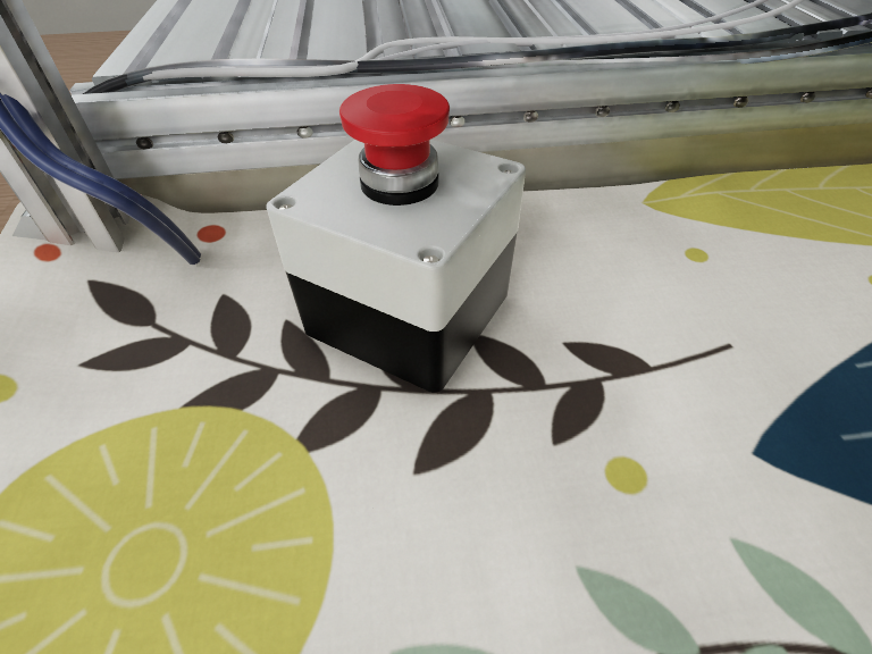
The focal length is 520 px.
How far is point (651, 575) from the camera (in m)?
0.161
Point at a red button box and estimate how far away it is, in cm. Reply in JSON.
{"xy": [425, 285], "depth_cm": 16.5}
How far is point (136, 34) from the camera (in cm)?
29.2
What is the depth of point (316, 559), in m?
0.166
